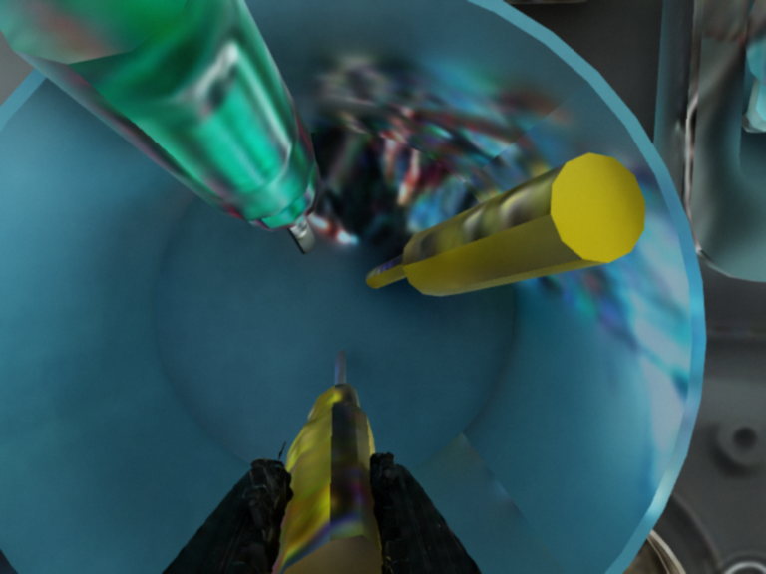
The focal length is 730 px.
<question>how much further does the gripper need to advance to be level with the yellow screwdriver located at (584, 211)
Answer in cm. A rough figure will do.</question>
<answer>Approximately 2 cm.</answer>
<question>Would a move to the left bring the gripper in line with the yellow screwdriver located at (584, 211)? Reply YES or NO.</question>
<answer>NO.</answer>
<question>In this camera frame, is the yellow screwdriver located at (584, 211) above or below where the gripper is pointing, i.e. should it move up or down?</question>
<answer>Up.</answer>
